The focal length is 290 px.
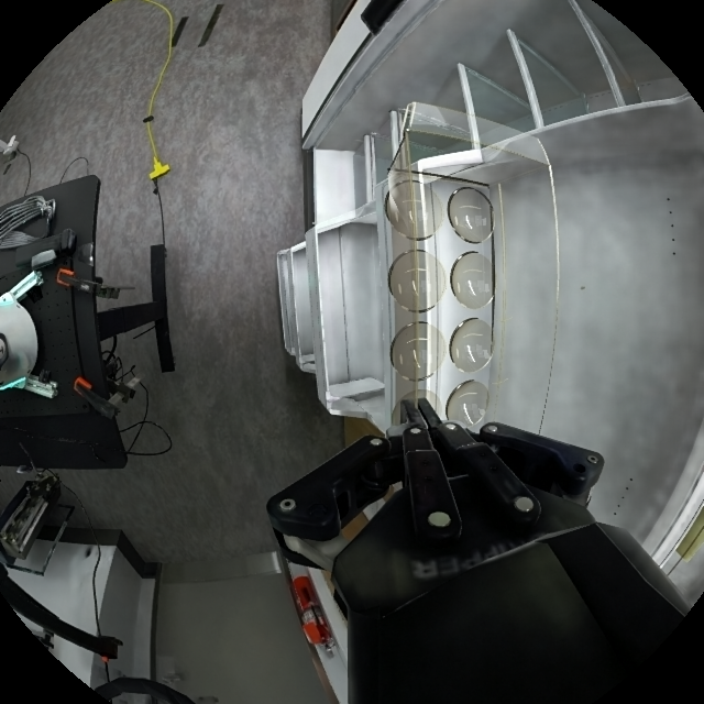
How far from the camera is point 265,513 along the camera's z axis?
1.670 metres

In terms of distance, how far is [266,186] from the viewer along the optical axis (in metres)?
1.288

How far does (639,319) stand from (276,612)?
6.782ft

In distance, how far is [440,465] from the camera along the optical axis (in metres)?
0.090

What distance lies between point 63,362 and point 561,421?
0.816 metres

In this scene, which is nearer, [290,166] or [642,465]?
[642,465]

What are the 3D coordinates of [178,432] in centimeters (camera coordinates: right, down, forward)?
(-95.1, 44.4, 137.6)

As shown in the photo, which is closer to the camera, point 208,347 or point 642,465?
point 642,465

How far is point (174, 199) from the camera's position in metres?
1.131

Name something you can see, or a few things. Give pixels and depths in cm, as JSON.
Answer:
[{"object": "freezer door", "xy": [381, 29], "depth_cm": 42.0}, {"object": "dark grey block", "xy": [51, 251], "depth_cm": 30.0}, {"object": "egg tray", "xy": [449, 339], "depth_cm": 21.1}, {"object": "tied grey cable", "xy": [51, 213], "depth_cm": 28.9}]

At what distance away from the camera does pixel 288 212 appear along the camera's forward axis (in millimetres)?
1362

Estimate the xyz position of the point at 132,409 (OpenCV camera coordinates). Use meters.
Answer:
(-1.183, 0.311, 1.254)

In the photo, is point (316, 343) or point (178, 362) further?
point (178, 362)

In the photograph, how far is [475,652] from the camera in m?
0.022

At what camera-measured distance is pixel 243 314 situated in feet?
4.573

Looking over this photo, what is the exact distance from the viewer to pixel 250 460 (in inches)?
61.48

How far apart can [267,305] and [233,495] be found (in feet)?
3.847

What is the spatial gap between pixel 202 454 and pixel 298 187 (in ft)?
5.091
